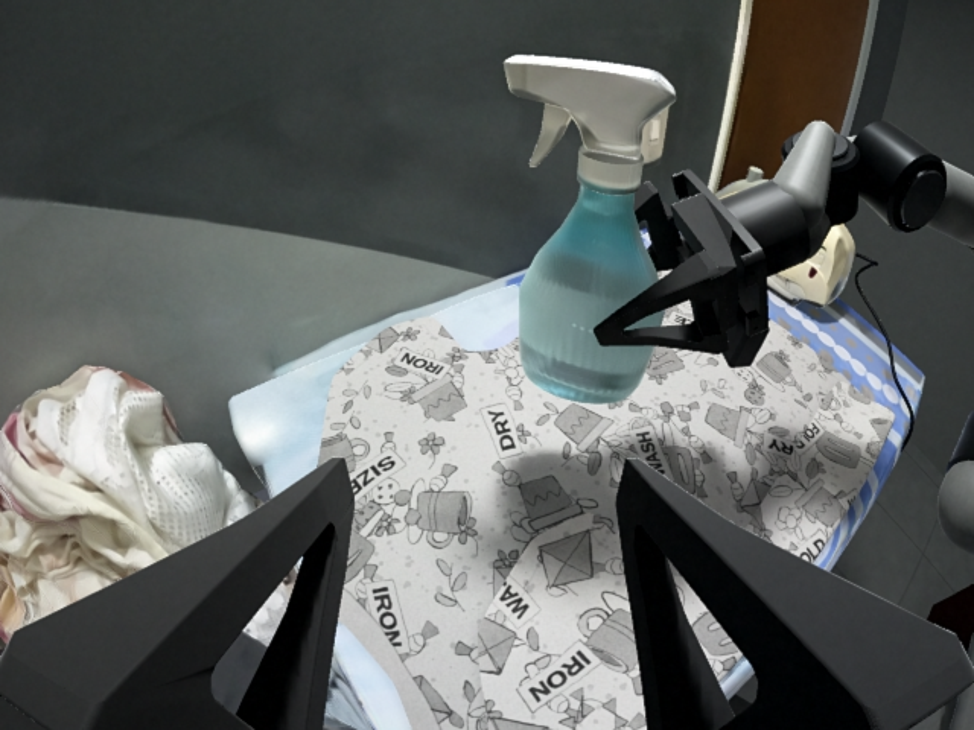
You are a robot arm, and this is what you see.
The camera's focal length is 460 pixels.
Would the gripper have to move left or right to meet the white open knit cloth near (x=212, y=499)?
Left

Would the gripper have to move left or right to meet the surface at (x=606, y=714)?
Right

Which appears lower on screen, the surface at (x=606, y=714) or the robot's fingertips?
The surface at (x=606, y=714)

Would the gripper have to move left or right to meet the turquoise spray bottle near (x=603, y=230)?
Right

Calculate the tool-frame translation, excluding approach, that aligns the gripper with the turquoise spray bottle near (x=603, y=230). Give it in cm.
6.2 cm right and 2.0 cm up

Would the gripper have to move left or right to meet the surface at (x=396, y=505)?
Left

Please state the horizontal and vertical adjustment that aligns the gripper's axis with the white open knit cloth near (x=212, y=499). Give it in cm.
28.7 cm left and 25.1 cm down

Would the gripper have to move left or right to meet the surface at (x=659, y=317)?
Right

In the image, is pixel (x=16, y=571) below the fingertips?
Yes

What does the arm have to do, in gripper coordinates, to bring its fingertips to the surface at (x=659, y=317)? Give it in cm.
10.5 cm right, 3.2 cm down and 17.0 cm forward

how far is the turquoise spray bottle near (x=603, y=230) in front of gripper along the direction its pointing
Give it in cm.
About 16.3 cm

